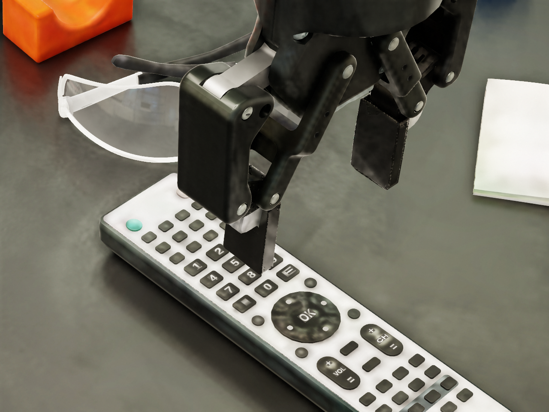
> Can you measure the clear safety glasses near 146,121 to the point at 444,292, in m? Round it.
0.16
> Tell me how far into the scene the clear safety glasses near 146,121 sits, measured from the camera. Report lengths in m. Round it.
0.93
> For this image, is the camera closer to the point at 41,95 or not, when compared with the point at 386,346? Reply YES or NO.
NO
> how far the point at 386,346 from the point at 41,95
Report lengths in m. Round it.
0.24
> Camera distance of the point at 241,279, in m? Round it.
0.87
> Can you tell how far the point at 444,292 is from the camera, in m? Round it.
0.90
